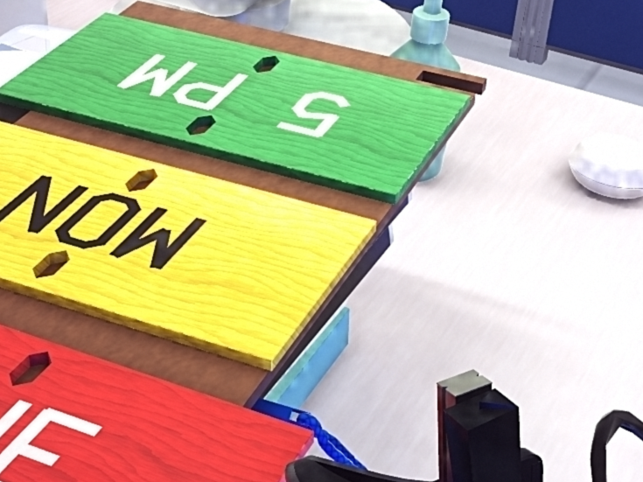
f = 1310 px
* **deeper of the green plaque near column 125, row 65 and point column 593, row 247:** point column 593, row 247
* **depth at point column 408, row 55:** 749 mm
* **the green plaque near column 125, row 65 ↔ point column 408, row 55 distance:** 196 mm
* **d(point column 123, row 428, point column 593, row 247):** 400 mm
